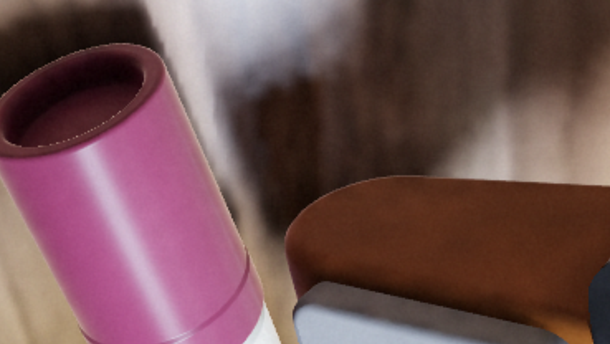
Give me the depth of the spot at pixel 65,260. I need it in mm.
Around 98 mm.

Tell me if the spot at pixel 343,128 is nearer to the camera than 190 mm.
Yep.

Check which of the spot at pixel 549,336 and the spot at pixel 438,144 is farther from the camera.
The spot at pixel 438,144.

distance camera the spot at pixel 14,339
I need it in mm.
Around 123 mm.

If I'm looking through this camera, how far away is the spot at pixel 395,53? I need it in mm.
Around 112 mm.

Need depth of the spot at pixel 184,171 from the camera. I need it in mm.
Around 98 mm.

